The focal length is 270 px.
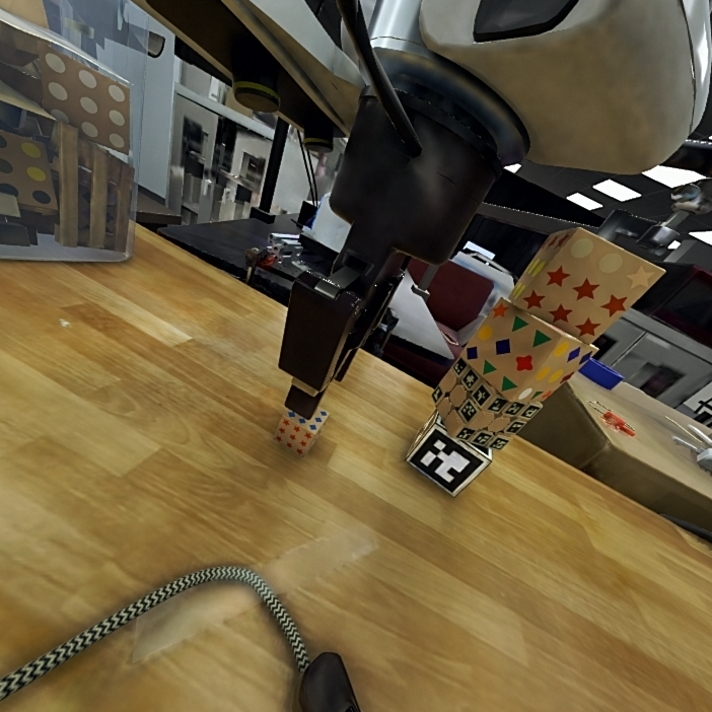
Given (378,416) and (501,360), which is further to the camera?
(378,416)

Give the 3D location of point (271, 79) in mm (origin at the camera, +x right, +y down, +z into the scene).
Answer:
(-35, -116, 117)

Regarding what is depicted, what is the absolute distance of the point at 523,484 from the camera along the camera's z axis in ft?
0.998

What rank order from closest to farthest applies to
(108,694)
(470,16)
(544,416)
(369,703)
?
(470,16) → (108,694) → (369,703) → (544,416)

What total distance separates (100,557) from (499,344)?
0.261 meters

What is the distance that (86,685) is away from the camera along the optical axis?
0.323ft

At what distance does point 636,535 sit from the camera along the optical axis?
31.1 cm

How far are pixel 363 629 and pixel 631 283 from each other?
254 millimetres

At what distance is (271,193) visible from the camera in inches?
32.93

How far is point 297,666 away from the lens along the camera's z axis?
121 mm

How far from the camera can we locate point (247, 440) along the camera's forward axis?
8.23 inches

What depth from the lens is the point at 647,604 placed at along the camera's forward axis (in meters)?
0.230

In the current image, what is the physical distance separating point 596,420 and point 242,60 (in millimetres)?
602

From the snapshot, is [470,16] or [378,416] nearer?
[470,16]

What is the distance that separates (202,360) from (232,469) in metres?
0.123

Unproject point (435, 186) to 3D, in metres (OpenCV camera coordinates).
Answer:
(0.034, -0.070, 0.112)

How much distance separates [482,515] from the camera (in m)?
0.240
